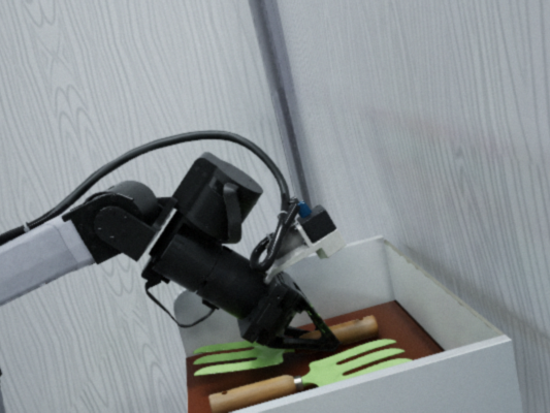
Say which is nearer to the lens: the green hand fork at (x=259, y=350) or the point at (x=452, y=356).
point at (x=452, y=356)
Which has the lower depth value, the point at (x=460, y=357) or the point at (x=189, y=347)?
point at (x=460, y=357)
Are the camera and the point at (x=384, y=408) separated by more than 20 cm? (Y/N)
Y
What's the depth to the point at (x=416, y=271) in centimetres?
69
Where along the depth axis is the point at (x=196, y=263), counting from the camera in centimetres?
66
Is the point at (x=227, y=395) more than 100 cm from where the picture was taken? (Y/N)
N
